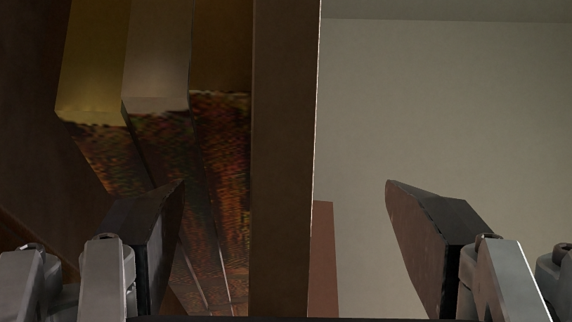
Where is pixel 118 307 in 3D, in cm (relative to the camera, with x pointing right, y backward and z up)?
(-2.3, -8.4, -2.0)

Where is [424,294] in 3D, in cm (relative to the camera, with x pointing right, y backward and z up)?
(3.1, -14.1, -3.0)

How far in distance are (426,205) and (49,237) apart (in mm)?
323

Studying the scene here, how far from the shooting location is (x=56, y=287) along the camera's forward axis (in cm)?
11.1

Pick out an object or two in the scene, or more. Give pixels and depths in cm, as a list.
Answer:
- wooden board (281, 220): 14.1 cm

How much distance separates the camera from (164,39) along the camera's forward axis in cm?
20.0

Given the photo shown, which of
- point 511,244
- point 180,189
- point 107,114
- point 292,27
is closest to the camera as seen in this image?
point 511,244

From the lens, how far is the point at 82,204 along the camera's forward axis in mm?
482

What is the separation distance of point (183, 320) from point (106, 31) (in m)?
0.14

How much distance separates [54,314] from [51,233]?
0.32 metres

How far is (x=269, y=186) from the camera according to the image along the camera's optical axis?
139mm

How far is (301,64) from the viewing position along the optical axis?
0.433 ft

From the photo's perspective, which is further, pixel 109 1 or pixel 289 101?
pixel 109 1

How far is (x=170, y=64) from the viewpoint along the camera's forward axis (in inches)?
7.73

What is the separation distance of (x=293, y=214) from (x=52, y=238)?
12.38 inches

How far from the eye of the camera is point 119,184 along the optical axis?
25.3 centimetres

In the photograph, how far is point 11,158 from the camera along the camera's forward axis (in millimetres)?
338

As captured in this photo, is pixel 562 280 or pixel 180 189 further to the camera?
pixel 180 189
